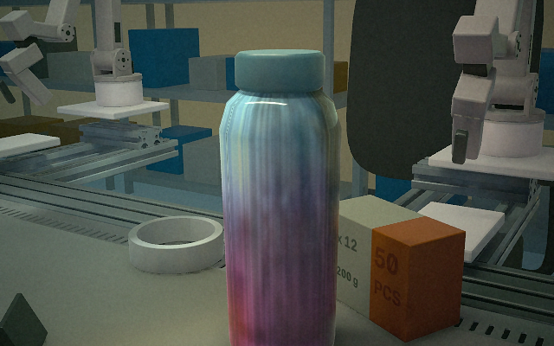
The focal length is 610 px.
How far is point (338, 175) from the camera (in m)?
0.37
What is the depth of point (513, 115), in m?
0.70
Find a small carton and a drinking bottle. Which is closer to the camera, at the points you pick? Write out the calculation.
Small carton: pixel (422, 278), depth ≈ 41.1 cm
Drinking bottle: pixel (279, 308), depth ≈ 36.7 cm
Compare the depths: 36.7 < 41.1
Closer to the camera: drinking bottle
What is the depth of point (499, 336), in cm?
42.9
